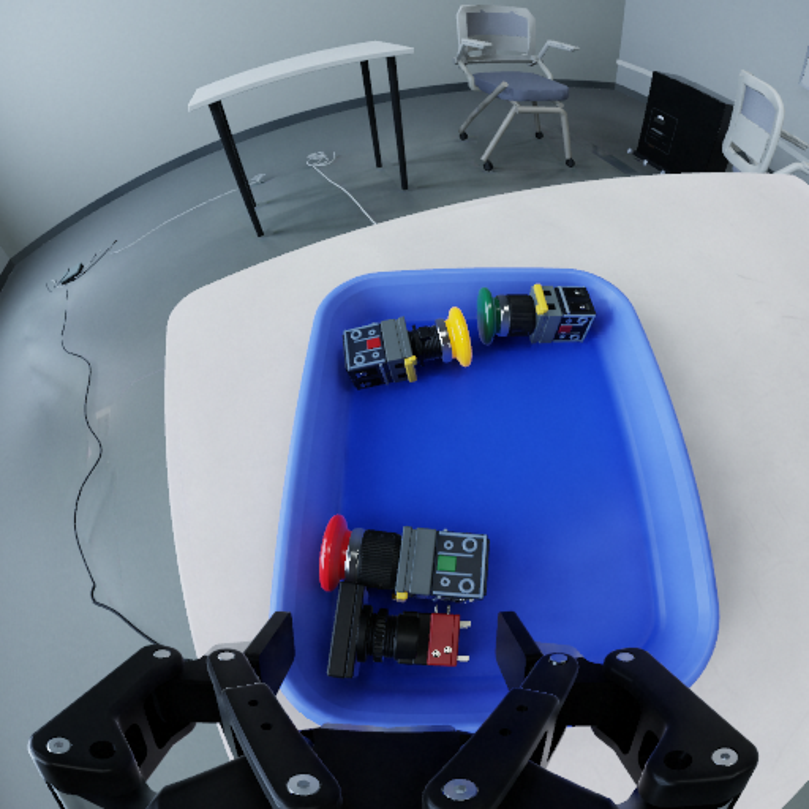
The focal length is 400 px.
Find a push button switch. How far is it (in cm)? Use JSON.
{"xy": [378, 365], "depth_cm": 24.0}
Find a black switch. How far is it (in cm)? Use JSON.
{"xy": [428, 631], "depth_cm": 16.5}
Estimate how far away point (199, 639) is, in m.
0.186
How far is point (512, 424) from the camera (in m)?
0.240
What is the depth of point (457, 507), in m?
0.216
